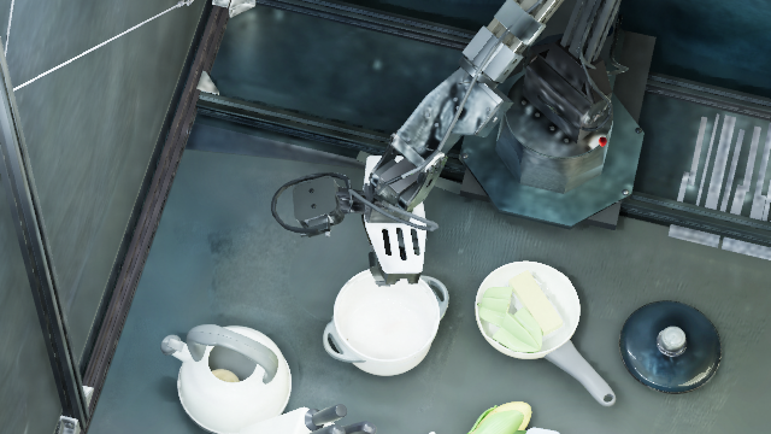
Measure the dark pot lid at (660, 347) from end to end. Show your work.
Real size ≈ 11.5 cm
Endpoints: (619, 347), (721, 347)
Apparent size = 721 − 619 = 102 px
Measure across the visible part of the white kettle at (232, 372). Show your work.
Real size ≈ 12.1 cm
Endpoints: (178, 393), (281, 354)
Apparent size = √((281 − 178)² + (393 − 354)²) = 110 px
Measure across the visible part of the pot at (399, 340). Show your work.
Real size ≈ 11.9 cm
Endpoints: (336, 297), (433, 339)
Apparent size = √((433 − 336)² + (339 − 297)²) = 106 px
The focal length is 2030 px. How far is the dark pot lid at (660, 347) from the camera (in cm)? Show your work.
Depth = focal length × real size / apparent size = 2030 × 11.5 / 102 = 228.9 cm
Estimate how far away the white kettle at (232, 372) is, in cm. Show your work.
Depth = focal length × real size / apparent size = 2030 × 12.1 / 110 = 223.3 cm
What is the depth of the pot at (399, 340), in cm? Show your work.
Depth = focal length × real size / apparent size = 2030 × 11.9 / 106 = 227.9 cm
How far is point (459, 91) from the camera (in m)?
2.034
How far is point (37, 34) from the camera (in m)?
1.759
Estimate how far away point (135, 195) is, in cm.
229.5
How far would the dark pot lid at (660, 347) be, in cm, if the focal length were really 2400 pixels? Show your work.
Depth = focal length × real size / apparent size = 2400 × 11.5 / 102 = 270.6 cm
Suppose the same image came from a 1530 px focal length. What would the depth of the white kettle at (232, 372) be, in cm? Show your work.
Depth = focal length × real size / apparent size = 1530 × 12.1 / 110 = 168.3 cm
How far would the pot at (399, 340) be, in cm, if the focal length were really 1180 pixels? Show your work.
Depth = focal length × real size / apparent size = 1180 × 11.9 / 106 = 132.5 cm
